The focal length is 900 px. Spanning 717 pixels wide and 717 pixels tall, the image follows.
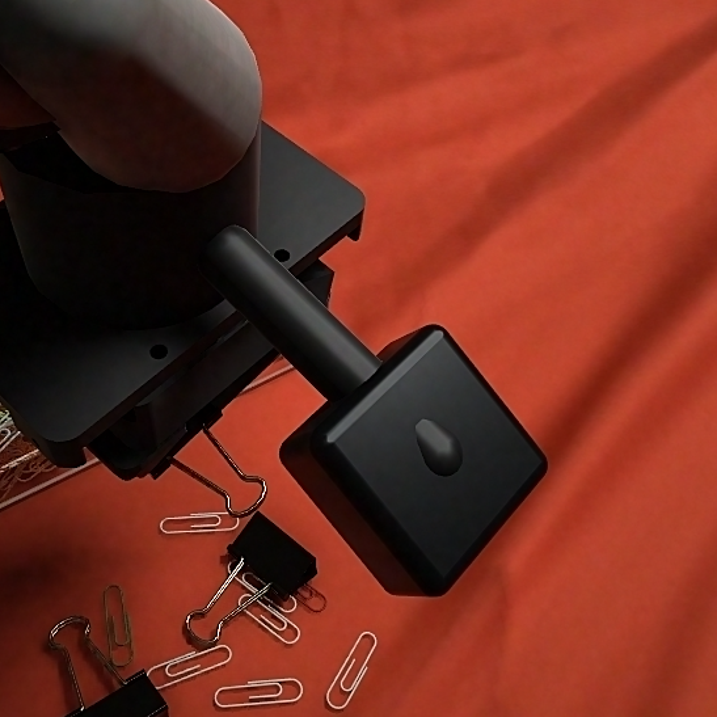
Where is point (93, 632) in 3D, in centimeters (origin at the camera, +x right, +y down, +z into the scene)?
(-9.7, 10.0, 33.2)

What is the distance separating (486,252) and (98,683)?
10.49 inches

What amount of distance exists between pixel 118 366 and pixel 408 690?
19.6cm

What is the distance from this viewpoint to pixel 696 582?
373 mm

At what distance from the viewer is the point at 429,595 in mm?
179

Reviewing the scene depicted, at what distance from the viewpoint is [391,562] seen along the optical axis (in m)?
0.18

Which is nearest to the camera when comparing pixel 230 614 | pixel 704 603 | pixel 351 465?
pixel 351 465

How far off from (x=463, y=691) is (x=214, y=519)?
117mm

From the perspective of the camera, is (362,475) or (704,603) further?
(704,603)

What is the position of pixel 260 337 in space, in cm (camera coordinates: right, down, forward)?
(-2.5, -0.6, 23.1)

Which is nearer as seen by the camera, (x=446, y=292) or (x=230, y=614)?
(x=230, y=614)

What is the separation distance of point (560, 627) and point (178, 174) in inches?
10.19

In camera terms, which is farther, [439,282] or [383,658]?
[439,282]

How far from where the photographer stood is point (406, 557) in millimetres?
176

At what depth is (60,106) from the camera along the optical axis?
0.12 meters

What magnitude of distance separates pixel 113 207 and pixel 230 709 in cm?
21.6

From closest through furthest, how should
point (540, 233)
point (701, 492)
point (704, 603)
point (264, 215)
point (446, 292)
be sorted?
point (264, 215), point (704, 603), point (701, 492), point (446, 292), point (540, 233)

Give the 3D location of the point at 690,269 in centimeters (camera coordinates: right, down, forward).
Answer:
(17.0, -4.6, 46.1)

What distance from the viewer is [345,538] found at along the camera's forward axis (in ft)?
0.62

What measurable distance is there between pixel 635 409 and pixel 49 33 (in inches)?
13.52

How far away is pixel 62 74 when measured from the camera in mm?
109

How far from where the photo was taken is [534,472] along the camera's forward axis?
0.631 feet

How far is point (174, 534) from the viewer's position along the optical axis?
0.36m
